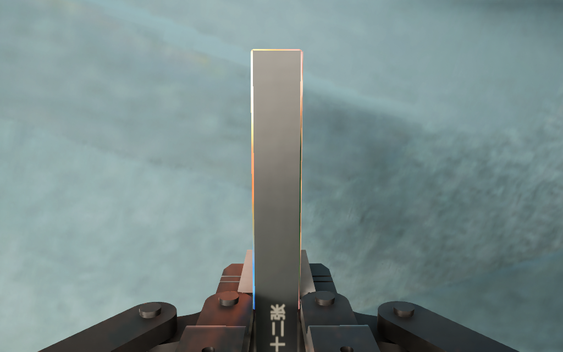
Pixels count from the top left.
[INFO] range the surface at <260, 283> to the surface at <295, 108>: 2 in
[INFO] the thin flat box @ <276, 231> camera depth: 5 in
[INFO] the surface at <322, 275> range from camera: 6 in
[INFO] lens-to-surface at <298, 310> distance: 5 in
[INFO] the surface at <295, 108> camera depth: 4 in
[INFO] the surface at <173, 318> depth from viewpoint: 4 in
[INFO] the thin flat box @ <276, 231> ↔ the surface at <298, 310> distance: 1 in
